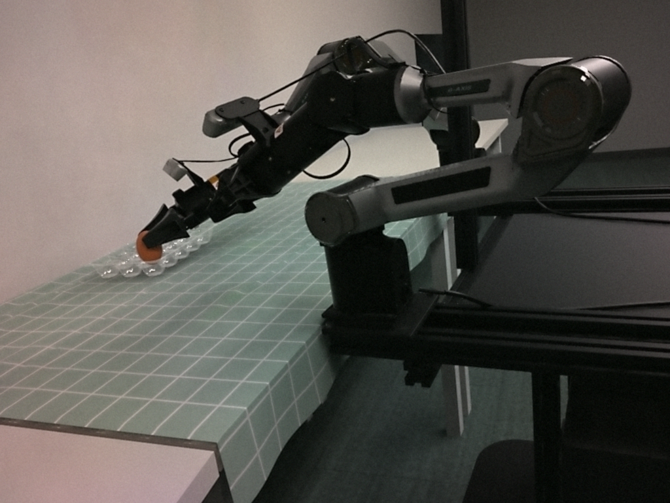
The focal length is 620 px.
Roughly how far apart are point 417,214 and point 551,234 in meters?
0.50

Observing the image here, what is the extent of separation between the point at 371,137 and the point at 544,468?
80.15 inches

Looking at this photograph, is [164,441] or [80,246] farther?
[80,246]

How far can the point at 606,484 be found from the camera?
82.9 cm

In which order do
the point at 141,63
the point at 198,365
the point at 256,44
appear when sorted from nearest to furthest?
1. the point at 198,365
2. the point at 141,63
3. the point at 256,44

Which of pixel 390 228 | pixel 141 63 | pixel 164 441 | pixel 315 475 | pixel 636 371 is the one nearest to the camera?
pixel 164 441

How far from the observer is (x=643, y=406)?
0.89 meters

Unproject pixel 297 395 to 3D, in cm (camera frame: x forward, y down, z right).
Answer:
(68.0, 15.9, -4.2)

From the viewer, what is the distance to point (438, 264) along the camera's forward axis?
5.316 feet

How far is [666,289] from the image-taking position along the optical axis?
2.582ft

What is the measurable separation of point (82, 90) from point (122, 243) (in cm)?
31.0

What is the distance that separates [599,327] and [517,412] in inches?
49.30

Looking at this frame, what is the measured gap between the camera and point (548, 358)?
64.2 cm

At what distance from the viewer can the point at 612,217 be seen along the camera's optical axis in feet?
3.53

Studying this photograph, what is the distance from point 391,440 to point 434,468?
18.1cm

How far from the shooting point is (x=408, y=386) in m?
2.06

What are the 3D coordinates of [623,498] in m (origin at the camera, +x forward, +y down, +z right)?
(0.825, 0.331, 0.388)

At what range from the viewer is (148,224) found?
1.05 meters

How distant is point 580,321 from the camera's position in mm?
684

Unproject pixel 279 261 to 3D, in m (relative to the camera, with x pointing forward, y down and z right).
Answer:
(1.025, 0.017, -0.092)

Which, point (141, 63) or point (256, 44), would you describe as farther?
point (256, 44)

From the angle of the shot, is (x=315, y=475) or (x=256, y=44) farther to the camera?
(x=256, y=44)

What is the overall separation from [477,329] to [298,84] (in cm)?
57.7
